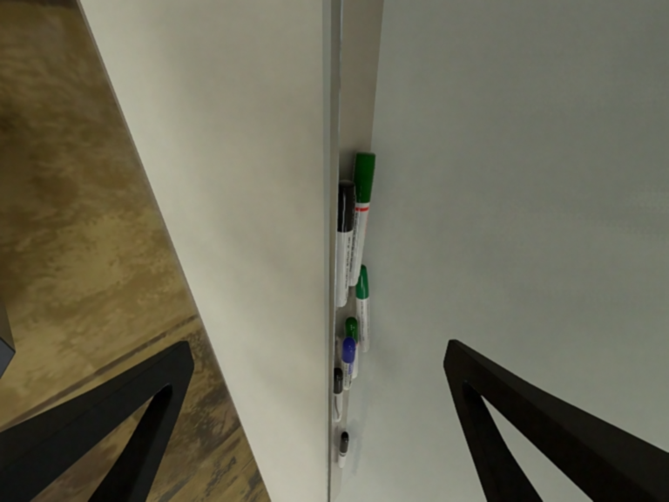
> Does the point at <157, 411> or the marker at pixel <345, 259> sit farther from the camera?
The marker at pixel <345, 259>.
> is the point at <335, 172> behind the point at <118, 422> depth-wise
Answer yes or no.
Yes.
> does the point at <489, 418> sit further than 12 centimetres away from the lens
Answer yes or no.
No.
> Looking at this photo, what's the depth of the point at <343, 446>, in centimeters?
Around 55.9 centimetres.
